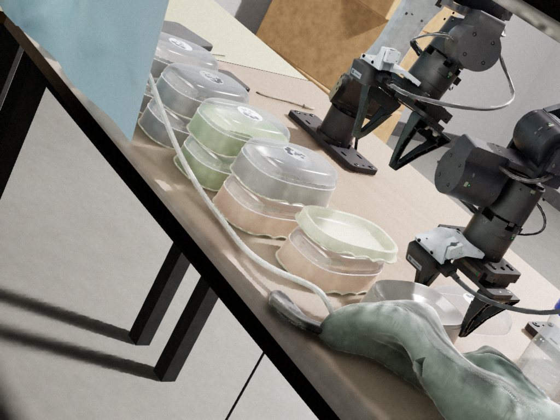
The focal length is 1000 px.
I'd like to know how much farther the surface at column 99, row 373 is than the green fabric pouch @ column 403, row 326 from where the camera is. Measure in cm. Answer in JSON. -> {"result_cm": 114}
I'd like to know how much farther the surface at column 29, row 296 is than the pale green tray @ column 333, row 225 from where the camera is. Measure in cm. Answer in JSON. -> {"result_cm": 105}
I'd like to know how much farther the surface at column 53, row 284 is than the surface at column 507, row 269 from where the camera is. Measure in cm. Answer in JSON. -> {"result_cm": 122}
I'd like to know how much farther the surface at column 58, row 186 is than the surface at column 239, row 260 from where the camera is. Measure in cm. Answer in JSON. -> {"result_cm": 171}
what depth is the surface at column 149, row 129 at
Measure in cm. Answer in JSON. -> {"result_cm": 141}
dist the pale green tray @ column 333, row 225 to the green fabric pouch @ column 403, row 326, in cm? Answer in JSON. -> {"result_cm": 25}
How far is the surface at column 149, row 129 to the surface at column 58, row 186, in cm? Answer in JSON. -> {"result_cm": 156}
